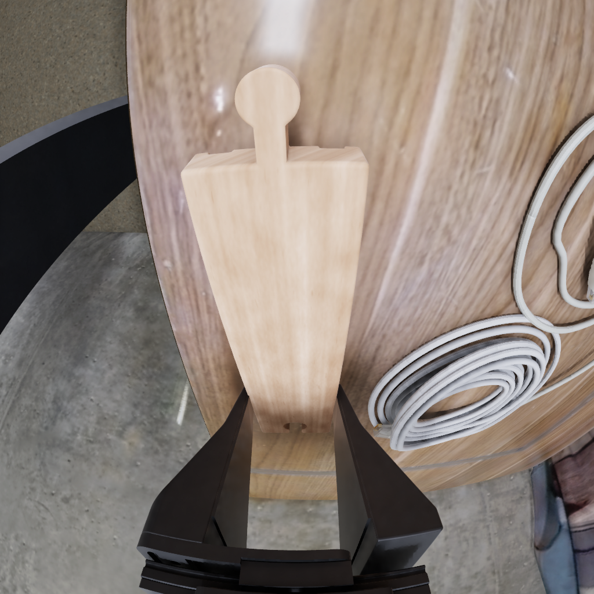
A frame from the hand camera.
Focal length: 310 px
The distance from the fingertips to the ethernet cable located at (493, 363) is 0.13 meters.
